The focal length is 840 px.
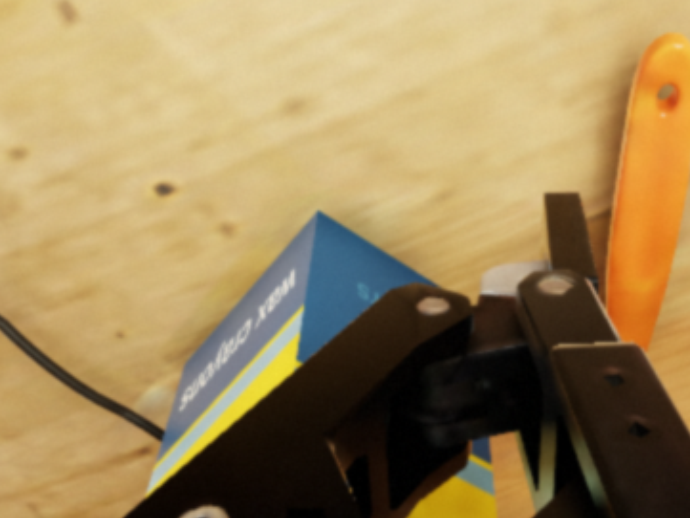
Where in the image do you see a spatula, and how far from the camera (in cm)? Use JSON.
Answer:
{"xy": [637, 266], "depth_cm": 21.6}

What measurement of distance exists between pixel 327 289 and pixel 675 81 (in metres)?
0.096

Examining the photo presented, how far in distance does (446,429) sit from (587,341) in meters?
0.026

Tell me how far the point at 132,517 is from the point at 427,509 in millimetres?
105

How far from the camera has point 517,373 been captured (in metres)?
0.122

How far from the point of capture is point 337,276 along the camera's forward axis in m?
0.217

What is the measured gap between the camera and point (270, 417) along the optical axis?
10.1cm

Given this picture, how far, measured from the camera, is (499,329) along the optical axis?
0.407 feet

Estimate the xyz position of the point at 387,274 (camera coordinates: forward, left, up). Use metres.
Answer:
(0.232, -0.012, -0.004)

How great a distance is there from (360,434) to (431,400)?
2.3 cm

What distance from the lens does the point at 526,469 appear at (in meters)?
0.124

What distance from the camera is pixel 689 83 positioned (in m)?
0.180

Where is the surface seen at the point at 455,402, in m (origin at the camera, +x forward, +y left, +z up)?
(0.124, -0.017, -0.021)

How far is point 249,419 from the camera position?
0.101 meters

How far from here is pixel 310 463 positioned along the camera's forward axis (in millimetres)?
93
